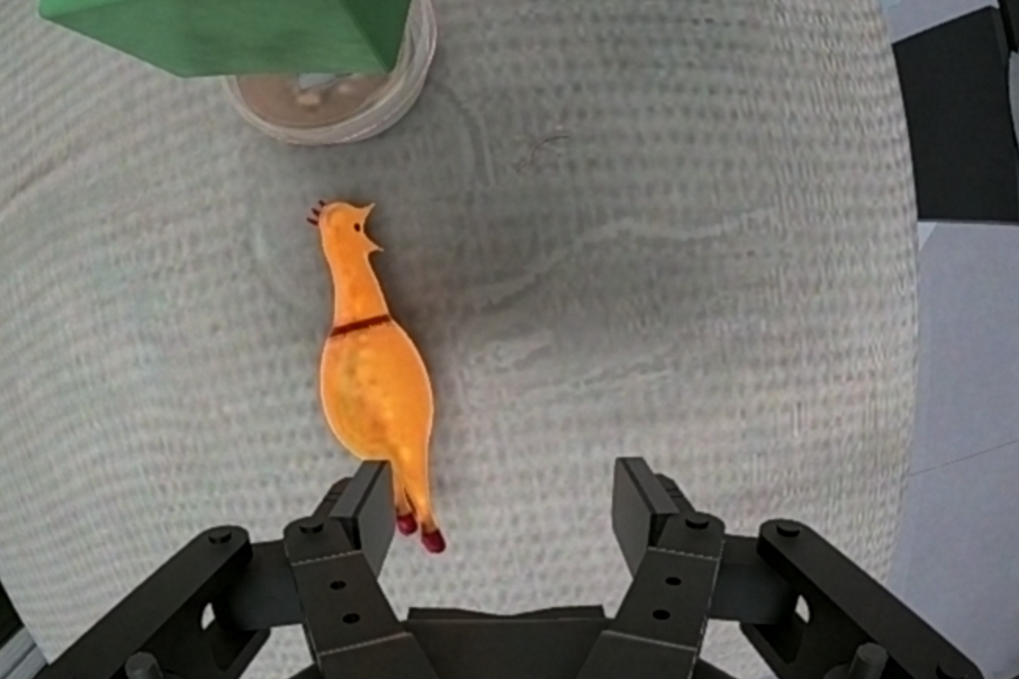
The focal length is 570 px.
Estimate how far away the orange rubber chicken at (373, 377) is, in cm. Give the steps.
True size ≈ 4.2 cm
Edge pixels: (320, 382), (427, 372)
Size in pixels = sqrt((427 - 320)^2 + (382 - 372)^2) = 107 px
Depth = focal length * true size / size in pixels = 570 * 4.2 / 107 = 22.4 cm
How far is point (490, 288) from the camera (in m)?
0.24
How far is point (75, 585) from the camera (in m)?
0.28
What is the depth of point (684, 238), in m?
0.23
